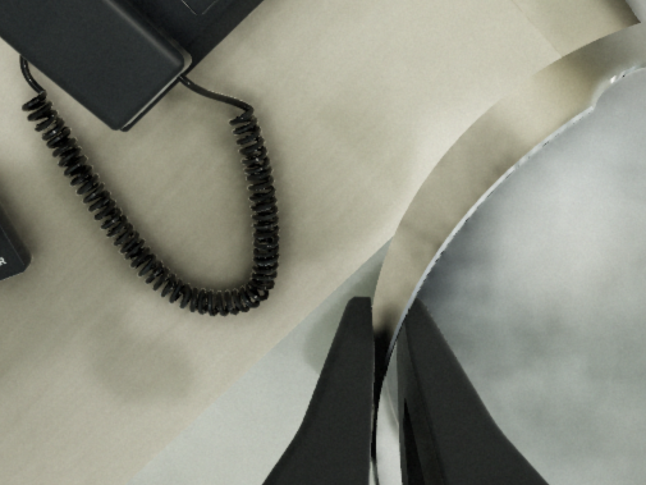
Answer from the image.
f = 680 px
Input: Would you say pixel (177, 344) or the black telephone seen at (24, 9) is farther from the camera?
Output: Ranking pixel (177, 344) and the black telephone seen at (24, 9) by depth, the farther comes out as pixel (177, 344).
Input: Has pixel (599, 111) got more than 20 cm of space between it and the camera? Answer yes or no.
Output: no
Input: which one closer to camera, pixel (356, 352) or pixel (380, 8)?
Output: Of pixel (356, 352) and pixel (380, 8), nearest the camera position is pixel (356, 352).
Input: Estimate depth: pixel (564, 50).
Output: The camera is separated from pixel (564, 50) by 37.6 cm.
